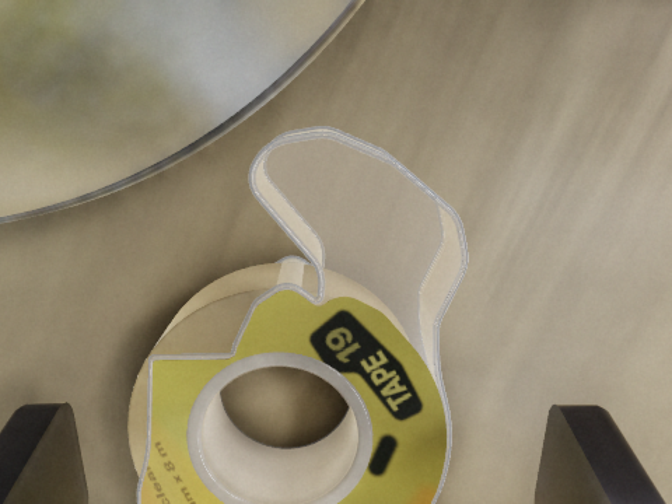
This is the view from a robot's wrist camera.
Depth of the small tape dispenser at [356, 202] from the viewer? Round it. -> 9 cm
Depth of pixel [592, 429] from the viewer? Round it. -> 8 cm
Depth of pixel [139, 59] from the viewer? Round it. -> 4 cm
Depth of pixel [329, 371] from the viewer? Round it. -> 10 cm
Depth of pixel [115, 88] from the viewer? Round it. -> 4 cm
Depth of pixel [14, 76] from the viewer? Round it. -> 3 cm
